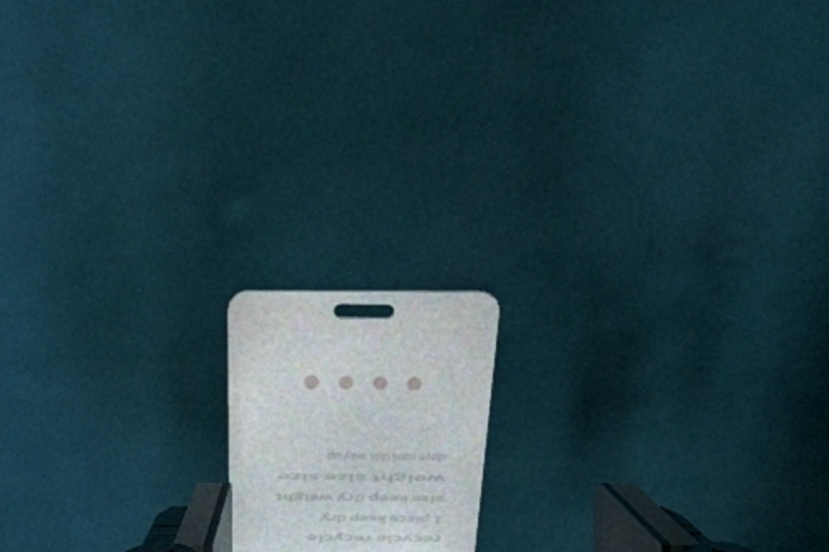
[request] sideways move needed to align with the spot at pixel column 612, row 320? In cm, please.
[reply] 4.3 centimetres right, more or less.
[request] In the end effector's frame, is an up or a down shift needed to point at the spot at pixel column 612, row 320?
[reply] It's up.
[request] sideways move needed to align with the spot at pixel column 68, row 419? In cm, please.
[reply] 7.4 centimetres left, more or less.
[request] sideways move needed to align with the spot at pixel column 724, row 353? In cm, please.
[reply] 6.8 centimetres right, more or less.
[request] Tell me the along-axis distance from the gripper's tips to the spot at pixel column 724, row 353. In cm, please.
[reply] 1.0 centimetres.
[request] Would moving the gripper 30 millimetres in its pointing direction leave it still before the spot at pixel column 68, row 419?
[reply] no
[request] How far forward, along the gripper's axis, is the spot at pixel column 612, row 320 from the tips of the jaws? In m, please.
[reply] Something like 0.007 metres.
